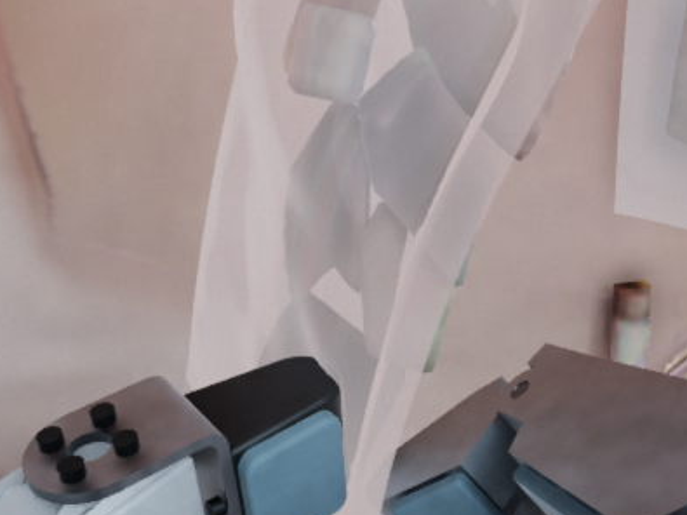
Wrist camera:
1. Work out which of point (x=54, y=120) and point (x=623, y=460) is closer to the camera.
point (x=623, y=460)
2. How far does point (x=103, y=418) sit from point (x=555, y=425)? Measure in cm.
7 cm
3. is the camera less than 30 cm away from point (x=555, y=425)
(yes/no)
yes
